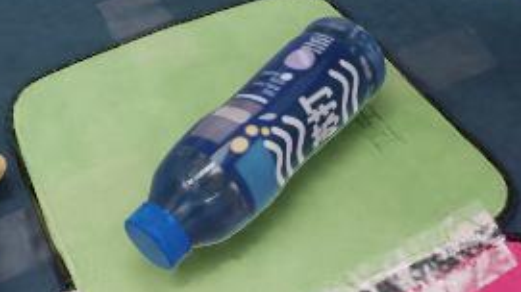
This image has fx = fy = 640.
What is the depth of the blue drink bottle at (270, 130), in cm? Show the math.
Real size ≈ 6.0 cm
Edges: (234, 94), (303, 163)
Size in pixels = √((303 - 234)² + (163 - 94)²) = 98 px
Depth = focal length · real size / size in pixels = 640 · 6.0 / 98 = 39.2 cm
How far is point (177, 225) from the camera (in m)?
0.352
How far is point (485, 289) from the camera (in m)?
0.385
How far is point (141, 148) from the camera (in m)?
0.448
